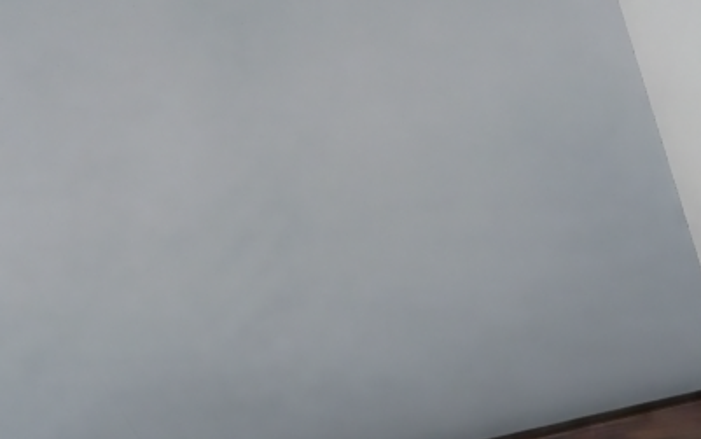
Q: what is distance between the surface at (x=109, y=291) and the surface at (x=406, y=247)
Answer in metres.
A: 0.111
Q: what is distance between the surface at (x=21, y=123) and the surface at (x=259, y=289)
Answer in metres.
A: 0.111
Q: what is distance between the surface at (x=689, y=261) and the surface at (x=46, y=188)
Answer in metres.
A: 0.235
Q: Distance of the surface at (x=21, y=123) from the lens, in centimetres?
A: 27.7
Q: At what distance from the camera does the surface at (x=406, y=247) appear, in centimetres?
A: 27.3
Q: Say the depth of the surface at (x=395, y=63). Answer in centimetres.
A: 27.7
